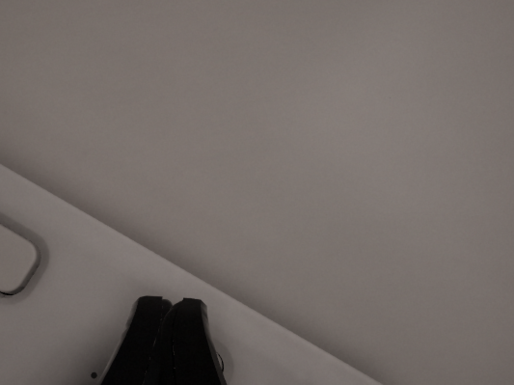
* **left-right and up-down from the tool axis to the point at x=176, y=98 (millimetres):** 2 left, 14 up
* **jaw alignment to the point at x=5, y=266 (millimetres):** 33 left, 1 up
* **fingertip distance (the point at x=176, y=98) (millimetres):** 75
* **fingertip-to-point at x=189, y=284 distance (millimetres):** 21
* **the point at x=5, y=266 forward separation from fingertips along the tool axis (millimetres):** 21
